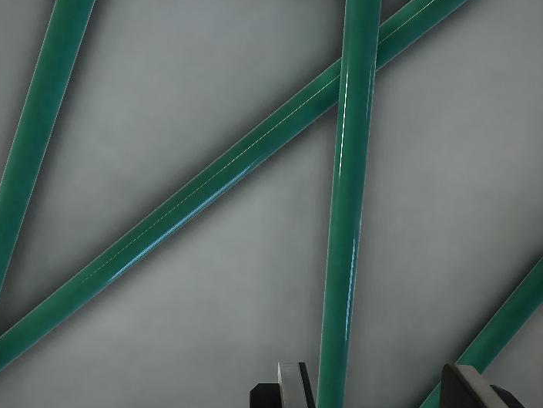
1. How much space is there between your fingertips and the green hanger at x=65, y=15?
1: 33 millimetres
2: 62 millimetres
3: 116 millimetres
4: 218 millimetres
3
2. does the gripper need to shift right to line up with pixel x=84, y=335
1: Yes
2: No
2
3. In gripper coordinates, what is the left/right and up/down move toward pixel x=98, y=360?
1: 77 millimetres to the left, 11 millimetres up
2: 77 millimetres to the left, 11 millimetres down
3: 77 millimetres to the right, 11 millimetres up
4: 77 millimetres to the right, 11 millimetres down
2
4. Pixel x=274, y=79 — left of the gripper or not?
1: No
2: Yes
2
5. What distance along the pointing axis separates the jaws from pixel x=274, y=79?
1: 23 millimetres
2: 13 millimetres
1
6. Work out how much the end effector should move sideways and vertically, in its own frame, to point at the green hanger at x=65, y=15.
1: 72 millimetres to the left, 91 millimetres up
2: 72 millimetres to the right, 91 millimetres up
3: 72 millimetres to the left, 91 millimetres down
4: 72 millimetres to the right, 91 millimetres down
1
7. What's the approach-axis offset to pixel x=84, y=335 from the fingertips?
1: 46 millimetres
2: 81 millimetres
1
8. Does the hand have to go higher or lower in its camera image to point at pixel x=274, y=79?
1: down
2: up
2
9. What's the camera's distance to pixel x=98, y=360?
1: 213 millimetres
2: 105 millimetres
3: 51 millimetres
1
